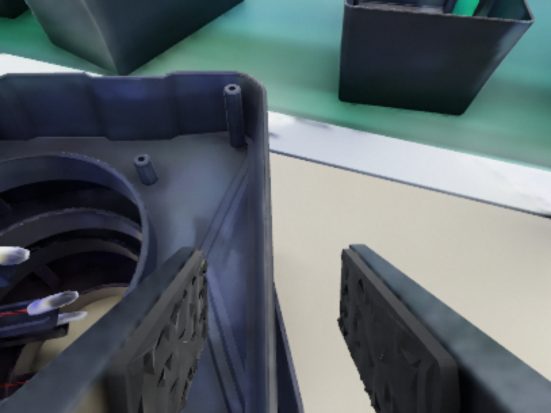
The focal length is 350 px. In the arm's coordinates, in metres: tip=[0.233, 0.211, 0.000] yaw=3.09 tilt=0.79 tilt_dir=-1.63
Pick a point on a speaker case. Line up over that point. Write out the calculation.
Speaker case: pixel (95, 0)
Going straight down, the gripper lands at: (273, 297)
Error right in the image ≈ -0.159 m
Error up in the image ≈ 0.330 m
Image right, in the arm's axes = (cos(yaw), sin(yaw)) = (cos(3.09), sin(3.09)) = (-0.999, 0.052)
Image up, in the arm's axes = (-sin(yaw), cos(yaw)) = (-0.052, -0.999)
Move = error right × image right + error up × image up = -0.159 × (-0.999, 0.052) + 0.330 × (-0.052, -0.999) = (0.142, -0.338) m
Goal = tip + move = (0.233, 0.211) + (0.142, -0.338) = (0.375, -0.127) m
Length of the move = √(0.142² + (-0.338)²) = 0.367 m
Lined up before moving (within 0.02 m)? 0.367 ≥ 0.02, so no
